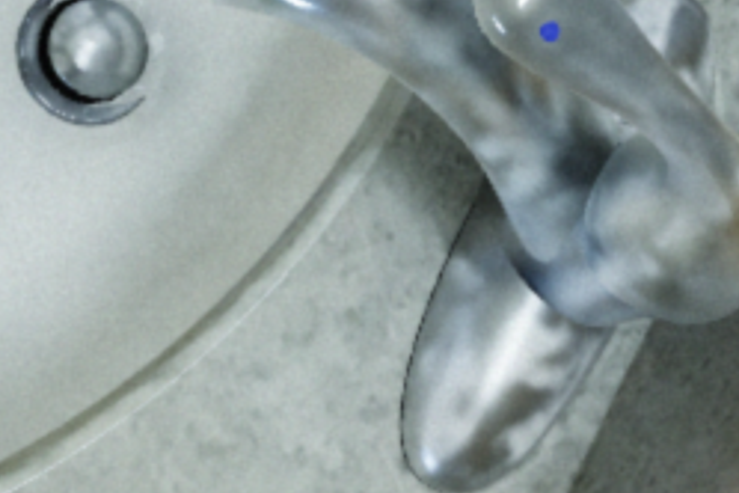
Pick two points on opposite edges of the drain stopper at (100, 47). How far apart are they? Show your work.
Actual size ≈ 3.4 cm
Edges: (51, 47), (147, 47)
Size in the image = 147 − 51 = 96 px
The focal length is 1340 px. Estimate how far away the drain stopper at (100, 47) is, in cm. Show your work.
Distance from the camera = focal length × actual size ÷ size in the image = 1340 × 3.4 ÷ 96 = 47.5 cm
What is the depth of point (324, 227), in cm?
35.8
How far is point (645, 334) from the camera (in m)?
0.397
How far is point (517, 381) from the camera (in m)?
0.355
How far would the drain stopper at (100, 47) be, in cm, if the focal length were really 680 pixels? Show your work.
Distance from the camera = focal length × actual size ÷ size in the image = 680 × 3.4 ÷ 96 = 24.1 cm
